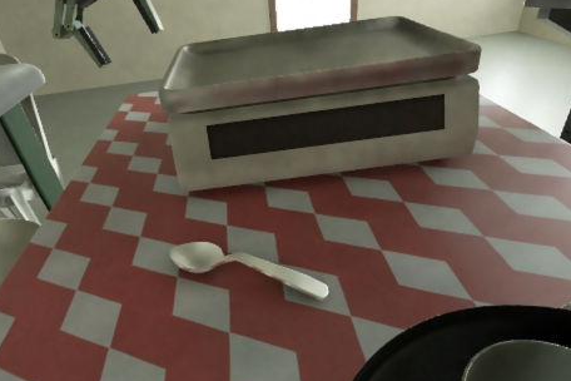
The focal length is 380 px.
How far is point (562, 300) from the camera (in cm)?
26.3
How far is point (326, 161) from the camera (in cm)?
41.2
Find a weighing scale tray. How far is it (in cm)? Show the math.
Location: (326, 57)
Edges: (161, 81), (466, 40)
Size in the image = √((466 - 161)² + (81 - 40)²) = 308 px
Physical size ≈ 34.2 cm
Distance = focal length · physical size / size in the image = 380 · 34.2 / 308 = 42.2 cm
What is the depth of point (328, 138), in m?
0.40
